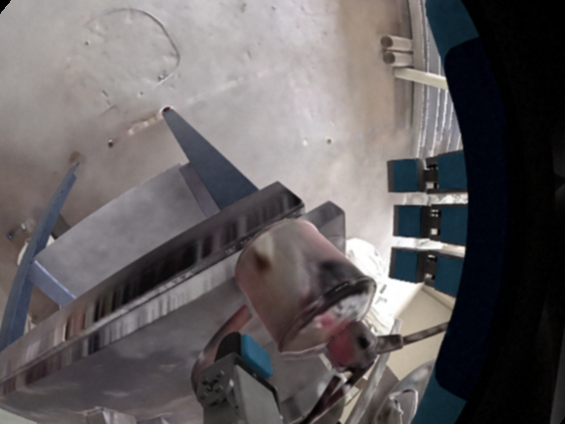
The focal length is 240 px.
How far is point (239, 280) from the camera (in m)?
0.171
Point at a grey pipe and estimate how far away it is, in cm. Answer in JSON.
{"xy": [385, 42], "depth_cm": 123.1}
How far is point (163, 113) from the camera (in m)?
0.806
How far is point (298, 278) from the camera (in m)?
0.132
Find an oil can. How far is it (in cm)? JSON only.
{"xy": [295, 280], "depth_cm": 13.2}
